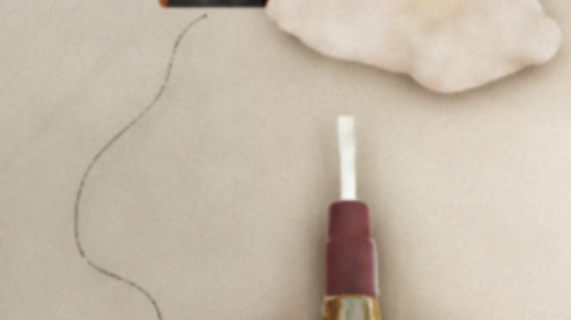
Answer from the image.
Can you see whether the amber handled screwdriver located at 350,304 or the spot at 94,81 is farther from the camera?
The spot at 94,81
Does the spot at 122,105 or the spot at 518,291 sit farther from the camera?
The spot at 122,105
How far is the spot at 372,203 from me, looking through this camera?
0.132 m
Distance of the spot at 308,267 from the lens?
0.127 m
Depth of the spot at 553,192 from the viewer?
0.130 m
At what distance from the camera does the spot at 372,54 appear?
0.143 m
